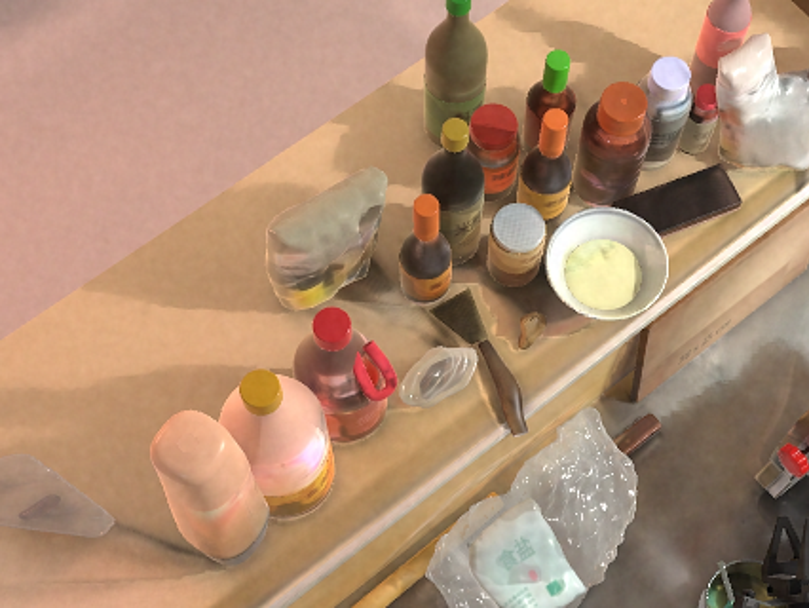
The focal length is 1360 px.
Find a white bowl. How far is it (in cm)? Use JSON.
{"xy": [604, 217], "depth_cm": 185.6}
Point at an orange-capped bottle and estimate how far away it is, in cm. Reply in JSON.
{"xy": [597, 173], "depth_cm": 184.9}
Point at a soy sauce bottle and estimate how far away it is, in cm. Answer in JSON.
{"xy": [540, 175], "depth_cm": 180.9}
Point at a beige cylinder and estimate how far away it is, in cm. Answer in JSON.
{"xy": [232, 508], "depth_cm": 154.0}
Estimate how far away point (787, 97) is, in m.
1.878
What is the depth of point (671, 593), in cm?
202.1
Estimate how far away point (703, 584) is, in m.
2.029
